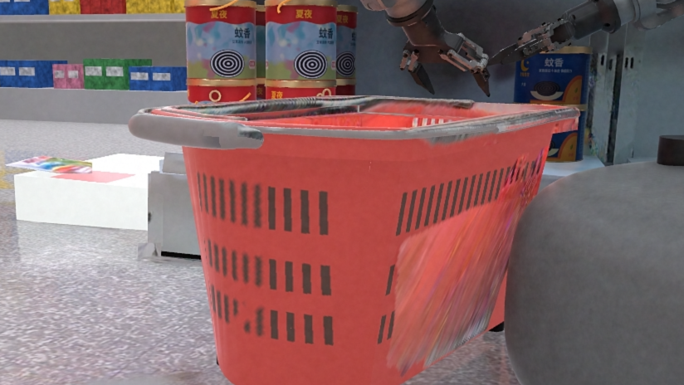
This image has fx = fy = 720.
I want the depth gap: how far behind pixel x=491, y=234 is the colourful packet at x=54, y=164? No need to be exact.
Answer:
The camera's distance to the colourful packet at x=54, y=164 is greater than its distance to pixel x=491, y=234 by 72cm.
How far is the colourful packet at x=54, y=164 located from the red shopping basket at x=351, y=265? No need to be exact.
Answer:
The real-world distance between the colourful packet at x=54, y=164 and the red shopping basket at x=351, y=265 is approximately 114cm.
From where this photo was taken, how far away is the red shopping basket at x=351, y=265? No need to be exact.
Answer:
The range from the camera to the red shopping basket at x=351, y=265 is 71cm.
How far is pixel x=618, y=275 to pixel x=631, y=383? No need to be exact.
Answer:
In the real scene, pixel x=618, y=275 and pixel x=631, y=383 are separated by 8cm, point to point.
From this vantage point, how far off is pixel x=574, y=178? No need to be exact.
Answer:
Pixel x=574, y=178 appears at a camera distance of 74cm.
Please report the distance between the lens and pixel x=678, y=205. No need to be exact.
Answer:
Relative to the camera, pixel x=678, y=205 sits at a depth of 59cm.
Give the depth of pixel x=618, y=275 relative to the camera. No need to be exact.
Answer:
Seen from the camera, pixel x=618, y=275 lies at a depth of 58cm.
What's the distance to pixel x=631, y=383 from the camera position? No need to be exact.
Answer:
The distance between the lens and pixel x=631, y=383 is 57cm.
